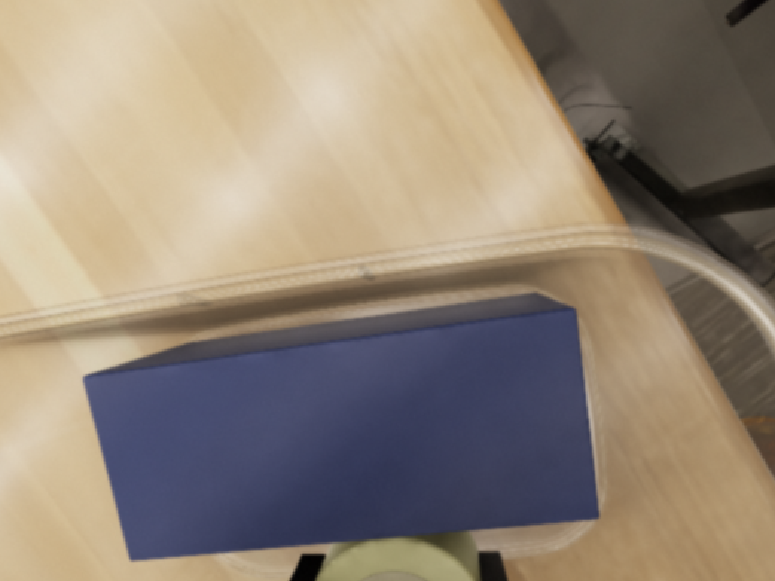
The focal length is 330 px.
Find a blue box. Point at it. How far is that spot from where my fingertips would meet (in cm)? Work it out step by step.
Where the fingertips would meet: at (403, 574), depth ≈ 10.5 cm
Blue box: at (435, 428), depth ≈ 8.3 cm
Ahead = object depth − fingertip depth = 8.3 − 10.5 = -2.2 cm
Right of the fingertips ≈ 0.9 cm
Down from the fingertips ≈ -5.5 cm
Distance = √(ahead² + right² + down²) = √((-2.2)² + 0.9² + (-5.5)²) = 6.0 cm
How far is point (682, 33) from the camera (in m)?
0.957
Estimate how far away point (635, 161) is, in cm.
84.7
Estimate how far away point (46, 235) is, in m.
0.127
